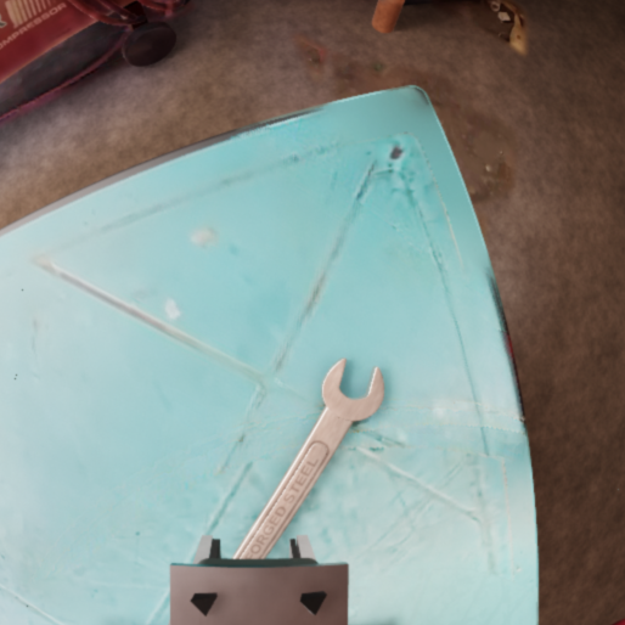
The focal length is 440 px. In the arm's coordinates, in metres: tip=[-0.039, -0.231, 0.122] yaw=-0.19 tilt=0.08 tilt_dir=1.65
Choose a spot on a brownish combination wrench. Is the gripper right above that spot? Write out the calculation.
Brownish combination wrench: pixel (274, 517)
Going straight down, the gripper lands at: (256, 504)
Offset right in the image: about 0.009 m
Offset up in the image: about -0.003 m
Image right, in the arm's axes = (cos(yaw), sin(yaw)) = (cos(-0.19), sin(-0.19)) = (0.982, -0.189)
Image up, in the arm's axes = (-sin(yaw), cos(yaw)) = (0.189, 0.982)
Move = offset right * image right + offset up * image up = 0.009 * (0.982, -0.189) + (-0.003) * (0.189, 0.982) = (0.008, -0.005) m
New position = tip + move = (-0.039, -0.231) + (0.008, -0.005) = (-0.031, -0.236) m
Distance to move = sqrt(0.008^2 + (-0.005)^2) = 0.009 m
Lined up (within 0.02 m)? 0.009 < 0.02, so yes
